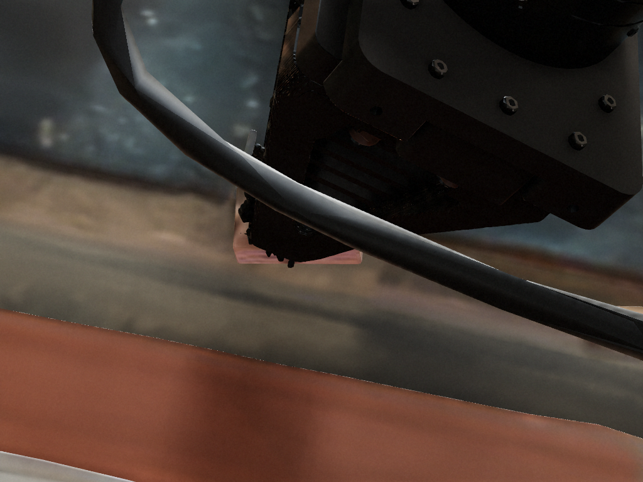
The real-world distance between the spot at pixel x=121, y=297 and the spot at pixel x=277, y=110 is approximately 12.7 cm.
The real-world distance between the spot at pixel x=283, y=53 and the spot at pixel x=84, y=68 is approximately 18.2 cm.
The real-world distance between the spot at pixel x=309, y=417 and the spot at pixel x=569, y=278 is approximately 10.5 cm.
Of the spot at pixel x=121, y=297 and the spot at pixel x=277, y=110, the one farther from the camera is the spot at pixel x=121, y=297.
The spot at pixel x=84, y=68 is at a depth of 49.7 cm.
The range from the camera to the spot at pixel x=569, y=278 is 45.8 cm.
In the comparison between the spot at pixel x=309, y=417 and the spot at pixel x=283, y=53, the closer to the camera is the spot at pixel x=283, y=53.
